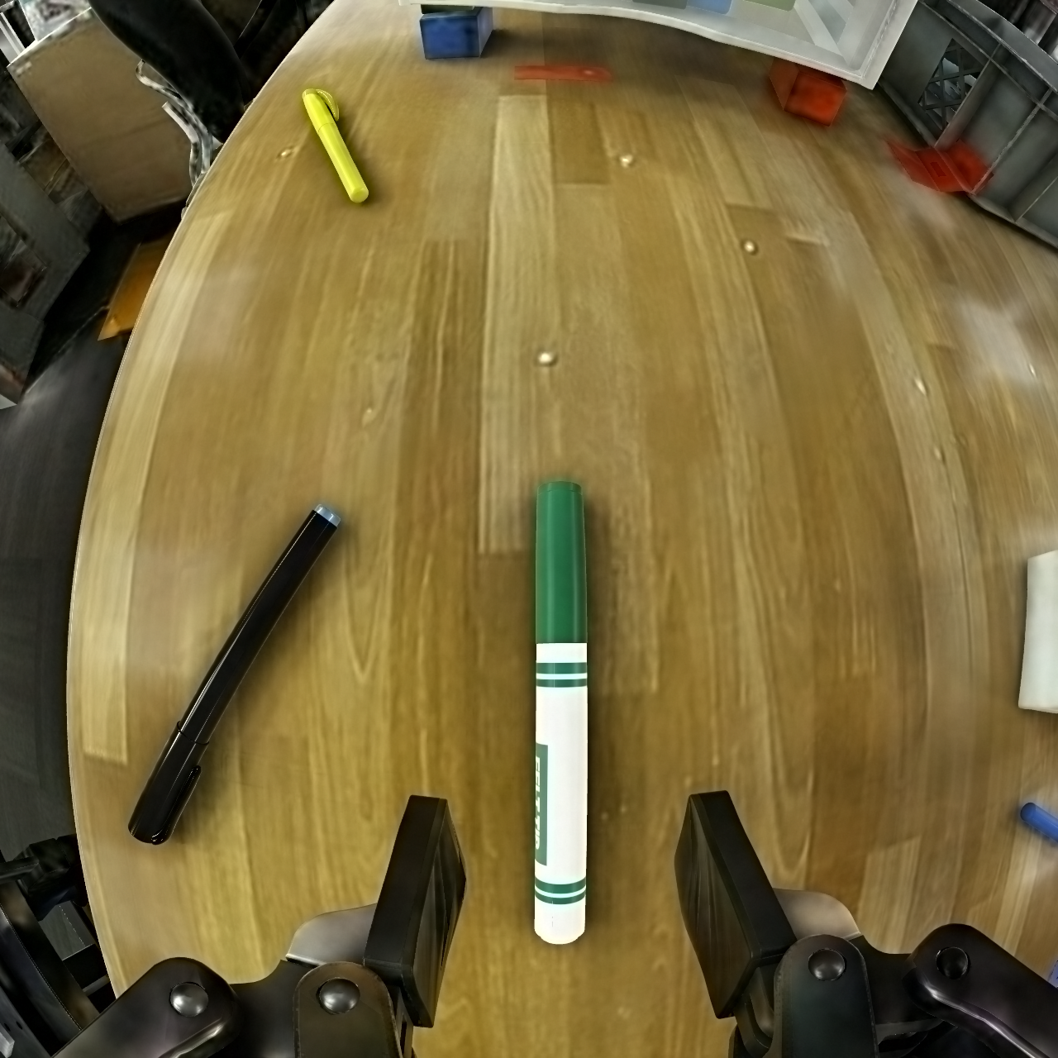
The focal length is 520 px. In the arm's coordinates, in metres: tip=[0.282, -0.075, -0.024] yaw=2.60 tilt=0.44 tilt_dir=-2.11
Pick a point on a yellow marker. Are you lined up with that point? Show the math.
Yellow marker: at (331, 143)
Going straight down, the gripper lands at: (561, 783)
Gap right in the picture: about -0.109 m
Gap up in the picture: about 0.270 m
Picture right, in the arm's axes = (cos(yaw), sin(yaw)) = (cos(2.60), sin(2.60)) = (-0.857, 0.516)
Picture up, in the arm's axes = (-sin(yaw), cos(yaw)) = (-0.516, -0.857)
Move = gap right * picture right + gap up * picture up = -0.109 * (-0.857, 0.516) + 0.270 * (-0.516, -0.857) = (-0.046, -0.288) m
New position = tip + move = (0.282, -0.075) + (-0.046, -0.288) = (0.236, -0.363) m
Distance to move = sqrt((-0.046)^2 + (-0.288)^2) = 0.292 m
Lined up (within 0.02 m)? 0.292 >= 0.02, so no
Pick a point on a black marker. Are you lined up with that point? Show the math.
Black marker: at (237, 650)
Going straight down, the gripper lands at: (561, 783)
Gap right in the picture: about -0.098 m
Gap up in the picture: about 0.032 m
Picture right, in the arm's axes = (cos(yaw), sin(yaw)) = (cos(2.60), sin(2.60)) = (-0.857, 0.516)
Picture up, in the arm's axes = (-sin(yaw), cos(yaw)) = (-0.516, -0.857)
Move = gap right * picture right + gap up * picture up = -0.098 * (-0.857, 0.516) + 0.032 * (-0.516, -0.857) = (0.067, -0.078) m
New position = tip + move = (0.282, -0.075) + (0.067, -0.078) = (0.349, -0.153) m
Distance to move = sqrt(0.067^2 + (-0.078)^2) = 0.103 m
Lined up (within 0.02 m)? 0.103 >= 0.02, so no
